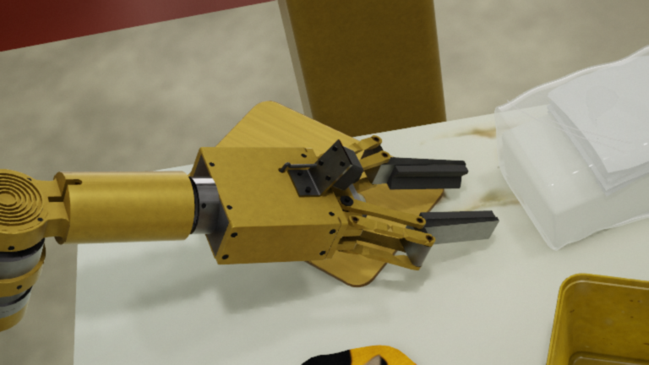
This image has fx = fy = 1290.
Which one is more distant from the lens: the plastic wrapper at pixel [552, 160] or the surface at [328, 2]?
=> The surface at [328, 2] is the farther one.
distance from camera to the surface at [265, 161] in cm?
=> Roughly 96.4 centimetres.
If I'm looking through this camera, how far away is the surface at [105, 191] in cm?
=> About 88.0 centimetres from the camera.
Depth to the surface at [571, 277], please. Use cm.
=> Approximately 90.9 centimetres.
In this picture, how far from the camera is the surface at [40, 234] in cm?
=> It's about 86.5 centimetres away.
